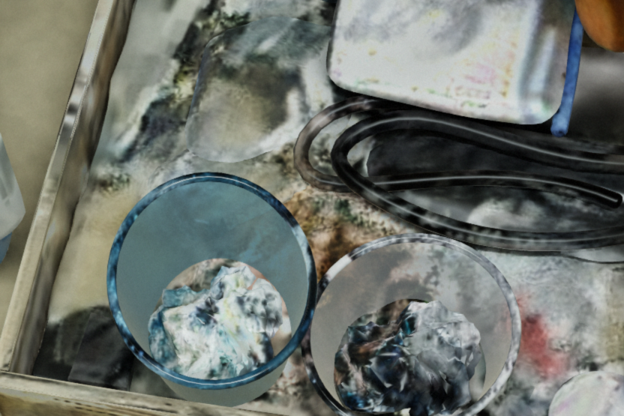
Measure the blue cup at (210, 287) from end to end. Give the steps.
Actual span ≈ 7.8 cm
Opposite edges: (142, 362), (284, 206)
Apparent span = √((284 − 142)² + (362 − 206)²) = 211 px
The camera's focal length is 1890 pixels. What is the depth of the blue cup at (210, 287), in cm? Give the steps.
Distance = focal length × actual span ÷ apparent span = 1890 × 7.8 ÷ 211 = 69.9 cm
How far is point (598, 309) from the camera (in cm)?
71.4
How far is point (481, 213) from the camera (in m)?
0.733
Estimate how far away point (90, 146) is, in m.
0.757
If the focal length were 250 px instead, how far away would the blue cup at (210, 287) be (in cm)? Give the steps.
Distance = focal length × actual span ÷ apparent span = 250 × 7.8 ÷ 211 = 9.2 cm
